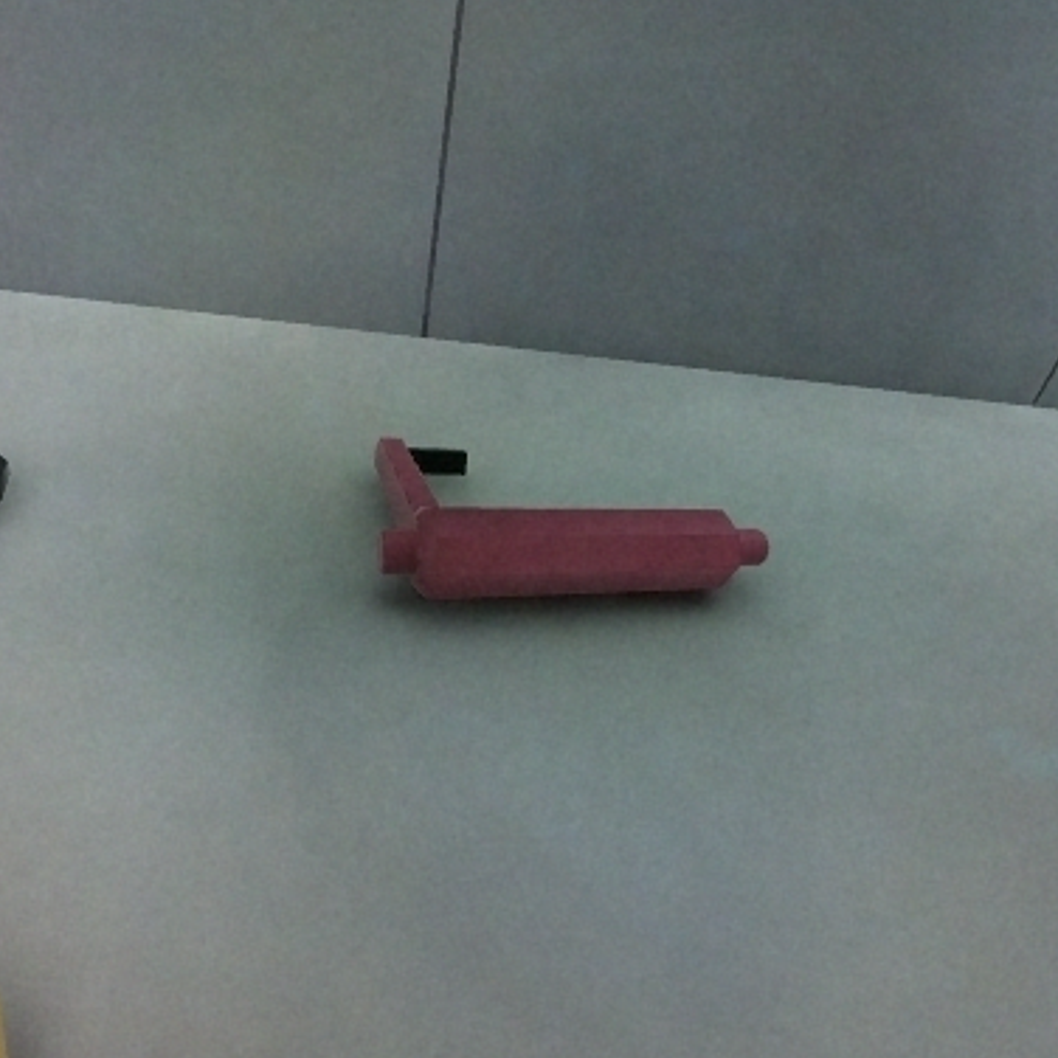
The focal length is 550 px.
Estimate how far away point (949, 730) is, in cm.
6.5
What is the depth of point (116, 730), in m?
0.051
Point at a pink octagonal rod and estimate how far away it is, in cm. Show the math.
Position in the image: (645, 561)
Opposite edges: (394, 515), (728, 577)
Size in the image = sqrt((728 - 394)^2 + (577 - 515)^2) = 340 px
Physical size: about 5.0 cm
Distance from the camera = focal length * physical size / size in the image = 550 * 5.0 / 340 = 8.1 cm
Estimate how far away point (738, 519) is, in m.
0.118
